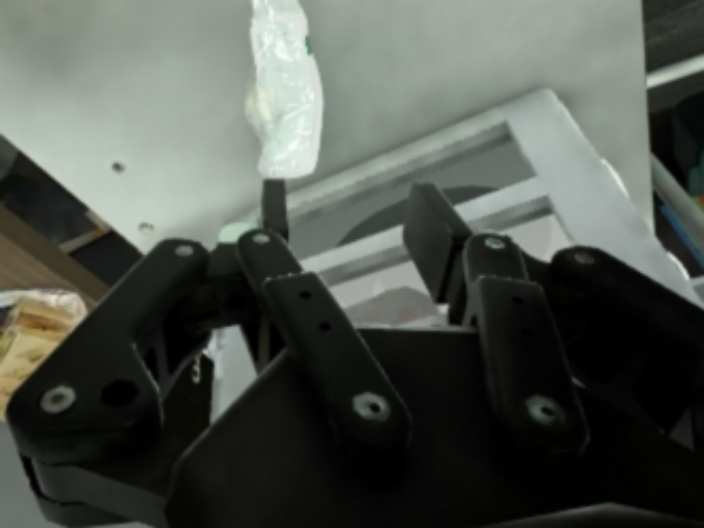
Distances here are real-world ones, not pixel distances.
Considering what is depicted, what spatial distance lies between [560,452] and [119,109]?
243 millimetres

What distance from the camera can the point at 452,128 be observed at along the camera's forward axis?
10.98 inches

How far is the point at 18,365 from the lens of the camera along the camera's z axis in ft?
1.522

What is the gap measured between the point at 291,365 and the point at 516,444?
1.41 inches

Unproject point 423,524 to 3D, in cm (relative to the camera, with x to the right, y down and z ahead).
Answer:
(0.7, 3.3, 6.9)

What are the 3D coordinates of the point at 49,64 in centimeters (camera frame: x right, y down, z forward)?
(-14.8, -9.6, 21.3)

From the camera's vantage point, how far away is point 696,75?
1.258m

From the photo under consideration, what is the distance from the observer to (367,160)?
290mm

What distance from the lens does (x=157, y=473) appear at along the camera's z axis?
2.89 inches

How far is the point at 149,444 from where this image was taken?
0.249 feet

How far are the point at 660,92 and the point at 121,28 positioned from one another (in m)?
1.333

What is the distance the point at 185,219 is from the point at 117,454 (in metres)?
0.248

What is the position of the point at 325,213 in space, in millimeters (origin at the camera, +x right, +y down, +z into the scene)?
(-23, -31, 306)

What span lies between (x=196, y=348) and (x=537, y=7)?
0.701 ft

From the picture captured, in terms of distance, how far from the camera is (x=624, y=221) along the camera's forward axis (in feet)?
0.704

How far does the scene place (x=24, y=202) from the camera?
713 millimetres

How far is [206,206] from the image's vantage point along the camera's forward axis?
0.976 feet
